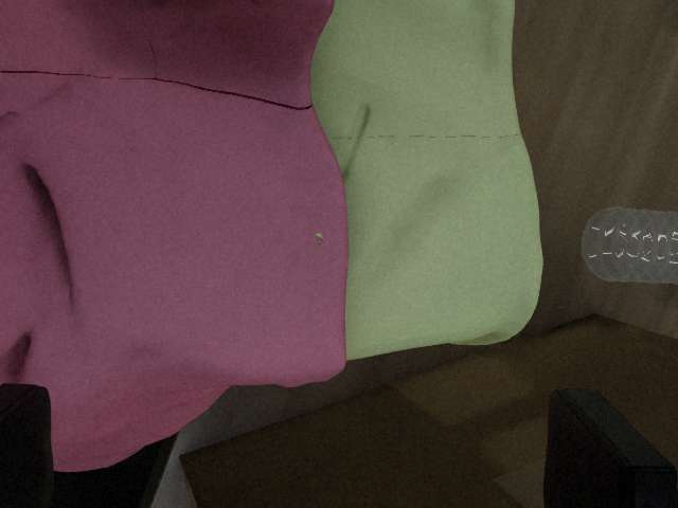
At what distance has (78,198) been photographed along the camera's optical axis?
7.01 inches

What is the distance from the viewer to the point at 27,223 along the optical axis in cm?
17.9

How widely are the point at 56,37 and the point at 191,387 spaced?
0.320 feet

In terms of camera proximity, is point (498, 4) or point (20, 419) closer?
point (20, 419)

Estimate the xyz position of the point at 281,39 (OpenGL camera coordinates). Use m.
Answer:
(-0.014, 0.050, -0.185)

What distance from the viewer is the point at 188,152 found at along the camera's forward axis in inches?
7.45

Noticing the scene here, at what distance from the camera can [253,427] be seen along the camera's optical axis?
1.900 ft

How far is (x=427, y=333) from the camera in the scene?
238 millimetres

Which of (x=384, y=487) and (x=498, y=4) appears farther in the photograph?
(x=384, y=487)

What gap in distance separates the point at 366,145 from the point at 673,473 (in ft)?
0.462

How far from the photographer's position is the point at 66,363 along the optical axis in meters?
0.177

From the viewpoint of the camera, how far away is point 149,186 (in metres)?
0.186

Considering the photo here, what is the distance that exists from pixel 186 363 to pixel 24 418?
0.079 metres

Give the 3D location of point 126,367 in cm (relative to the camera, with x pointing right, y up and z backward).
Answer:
(-5.0, -2.7, -18.6)

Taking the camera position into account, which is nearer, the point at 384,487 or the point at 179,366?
the point at 179,366

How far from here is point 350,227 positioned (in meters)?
0.219

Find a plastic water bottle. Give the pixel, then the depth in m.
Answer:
[620, 234], 0.595 m

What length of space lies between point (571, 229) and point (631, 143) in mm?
88
